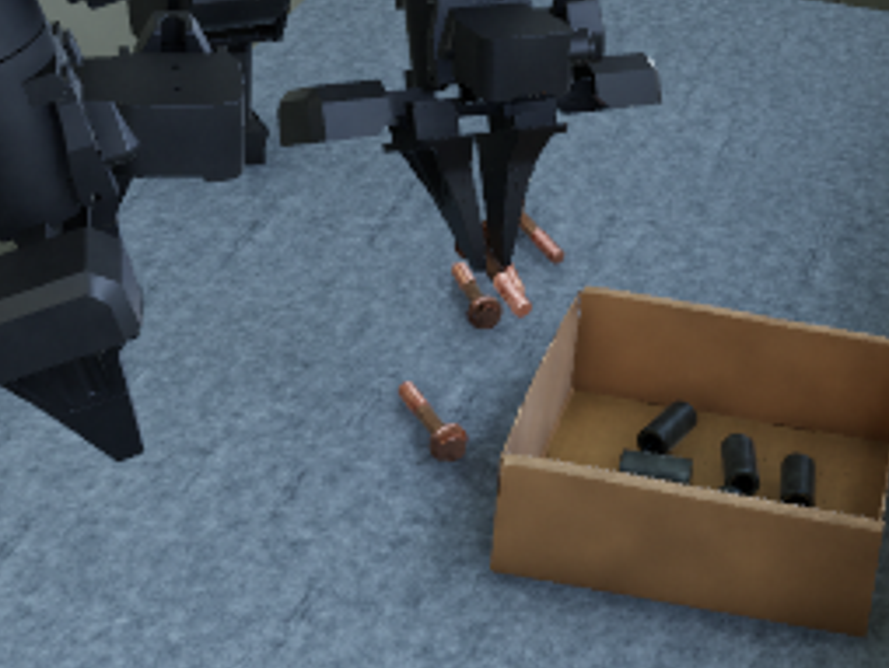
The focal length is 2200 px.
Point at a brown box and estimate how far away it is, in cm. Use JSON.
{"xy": [582, 512], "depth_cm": 102.2}
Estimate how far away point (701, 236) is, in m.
1.396
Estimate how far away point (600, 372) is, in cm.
119.6
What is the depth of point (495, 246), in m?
1.112
